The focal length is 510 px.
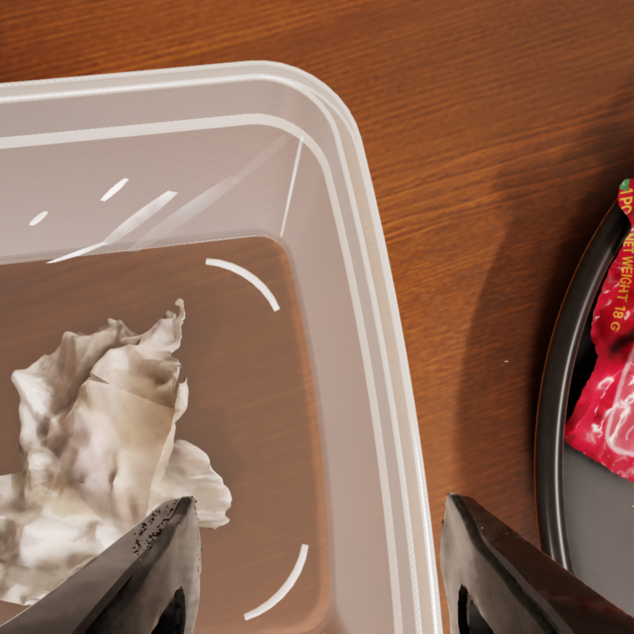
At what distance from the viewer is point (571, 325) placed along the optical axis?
18.9cm

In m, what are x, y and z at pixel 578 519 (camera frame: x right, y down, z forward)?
(0.105, 0.081, 0.203)

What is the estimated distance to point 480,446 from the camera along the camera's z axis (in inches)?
8.19

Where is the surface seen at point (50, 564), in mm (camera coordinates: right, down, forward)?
(-86, 80, 163)

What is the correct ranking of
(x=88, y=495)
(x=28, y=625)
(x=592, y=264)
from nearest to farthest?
(x=28, y=625), (x=88, y=495), (x=592, y=264)

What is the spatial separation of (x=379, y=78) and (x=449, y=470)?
0.169m

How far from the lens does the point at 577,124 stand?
0.223 meters

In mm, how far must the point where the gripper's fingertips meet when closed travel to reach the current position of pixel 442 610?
153

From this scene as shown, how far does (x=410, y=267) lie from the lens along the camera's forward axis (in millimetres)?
213

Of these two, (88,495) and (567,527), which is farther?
(567,527)

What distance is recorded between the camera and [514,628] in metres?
0.053

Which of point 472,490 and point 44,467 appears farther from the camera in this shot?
point 472,490

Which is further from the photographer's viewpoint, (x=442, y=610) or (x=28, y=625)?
(x=442, y=610)

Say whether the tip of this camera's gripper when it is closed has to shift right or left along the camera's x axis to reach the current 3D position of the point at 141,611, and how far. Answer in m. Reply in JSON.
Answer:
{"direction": "left", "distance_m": 0.019}

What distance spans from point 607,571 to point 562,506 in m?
0.045

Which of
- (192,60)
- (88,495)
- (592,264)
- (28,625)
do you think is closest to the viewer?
(28,625)

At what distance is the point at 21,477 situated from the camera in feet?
0.598

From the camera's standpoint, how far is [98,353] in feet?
0.624

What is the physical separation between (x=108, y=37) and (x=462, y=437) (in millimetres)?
225

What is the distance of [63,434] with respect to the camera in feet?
0.585

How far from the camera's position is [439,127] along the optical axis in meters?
0.219

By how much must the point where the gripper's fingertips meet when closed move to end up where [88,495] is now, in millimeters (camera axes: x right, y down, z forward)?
(-76, 24, 86)

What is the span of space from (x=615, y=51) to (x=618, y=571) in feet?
0.728

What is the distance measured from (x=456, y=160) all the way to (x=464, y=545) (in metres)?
0.184

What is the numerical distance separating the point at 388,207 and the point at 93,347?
130 millimetres

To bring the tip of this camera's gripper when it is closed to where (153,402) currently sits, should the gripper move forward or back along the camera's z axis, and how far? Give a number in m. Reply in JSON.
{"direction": "forward", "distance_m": 0.086}

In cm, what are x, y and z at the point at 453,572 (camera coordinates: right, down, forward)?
(2.0, 3.8, 7.5)
